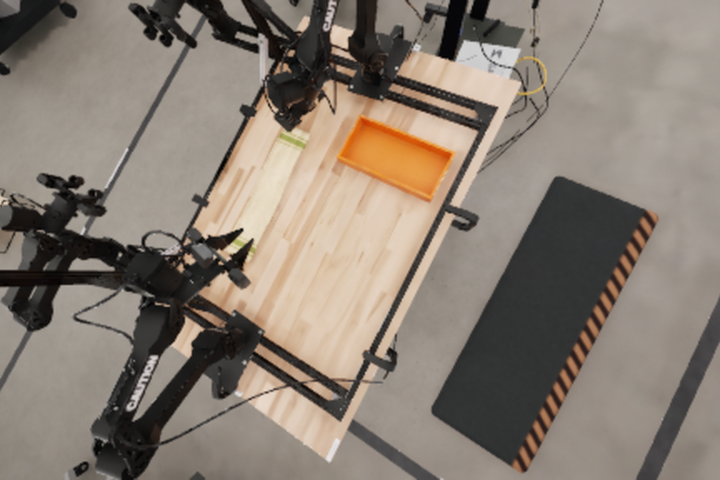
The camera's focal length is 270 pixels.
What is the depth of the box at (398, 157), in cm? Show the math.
Actual span: about 31.4 cm
Endpoints: (348, 135), (443, 177)
Span in pixels = sqrt((443 - 348)^2 + (177 - 135)^2) = 104 px
Distance from the camera = focal length * actual span / span in pixels = 270 * 31.4 / 104 = 81.5 cm
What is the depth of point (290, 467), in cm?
158.2
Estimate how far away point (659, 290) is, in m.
1.353
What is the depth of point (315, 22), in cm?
58.1
